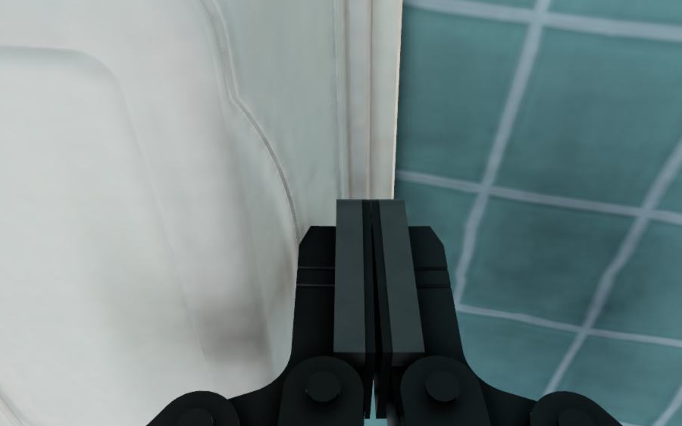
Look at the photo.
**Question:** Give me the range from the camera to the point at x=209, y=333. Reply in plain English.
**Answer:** The point at x=209, y=333 is at a depth of 11.5 centimeters.

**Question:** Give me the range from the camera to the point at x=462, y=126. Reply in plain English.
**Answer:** The point at x=462, y=126 is at a depth of 14.6 centimeters.

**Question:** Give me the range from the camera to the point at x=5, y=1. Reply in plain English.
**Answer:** The point at x=5, y=1 is at a depth of 7.5 centimeters.

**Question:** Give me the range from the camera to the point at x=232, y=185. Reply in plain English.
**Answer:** The point at x=232, y=185 is at a depth of 9.3 centimeters.

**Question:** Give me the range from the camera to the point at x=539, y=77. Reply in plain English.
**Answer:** The point at x=539, y=77 is at a depth of 13.4 centimeters.

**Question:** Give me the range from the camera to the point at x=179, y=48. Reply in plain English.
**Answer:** The point at x=179, y=48 is at a depth of 7.6 centimeters.

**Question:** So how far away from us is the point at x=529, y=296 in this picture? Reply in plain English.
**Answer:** The estimated depth of the point at x=529, y=296 from the camera is 18.3 centimeters.

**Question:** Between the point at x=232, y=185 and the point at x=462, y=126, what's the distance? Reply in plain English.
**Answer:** The segment joining the point at x=232, y=185 and the point at x=462, y=126 has a length of 7.1 centimeters.

